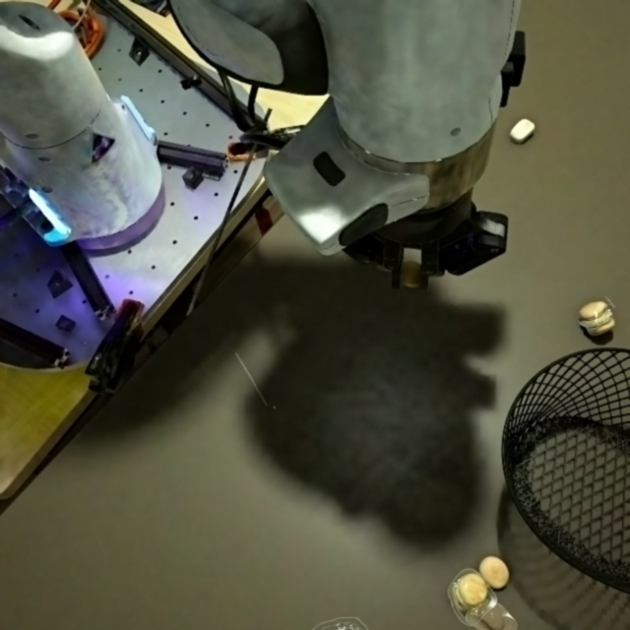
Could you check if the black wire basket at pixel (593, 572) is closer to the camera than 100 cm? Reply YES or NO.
YES
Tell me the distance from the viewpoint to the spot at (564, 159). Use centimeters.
That's 73.5 cm.
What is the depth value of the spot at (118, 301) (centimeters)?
It's roughly 78.6 cm from the lens.
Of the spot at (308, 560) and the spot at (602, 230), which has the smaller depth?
Closer: the spot at (308, 560)
